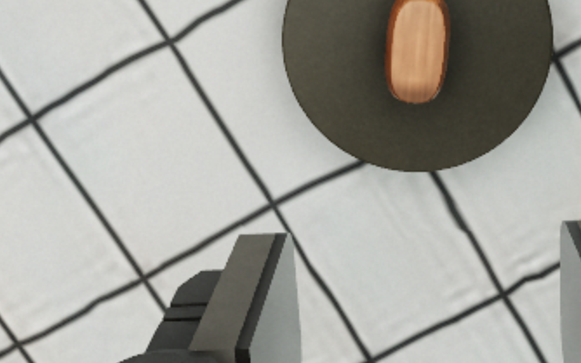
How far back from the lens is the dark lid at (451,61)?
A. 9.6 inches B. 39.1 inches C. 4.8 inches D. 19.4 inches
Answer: A.
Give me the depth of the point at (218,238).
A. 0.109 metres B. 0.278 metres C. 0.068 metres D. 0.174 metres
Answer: B.
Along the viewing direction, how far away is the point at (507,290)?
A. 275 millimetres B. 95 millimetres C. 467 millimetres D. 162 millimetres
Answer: A.
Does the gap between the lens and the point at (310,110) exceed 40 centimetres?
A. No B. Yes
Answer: A.
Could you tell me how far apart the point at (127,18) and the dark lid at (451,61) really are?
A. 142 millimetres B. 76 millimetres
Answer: B.
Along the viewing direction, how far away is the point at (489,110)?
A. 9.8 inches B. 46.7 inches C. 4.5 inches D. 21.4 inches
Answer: A.
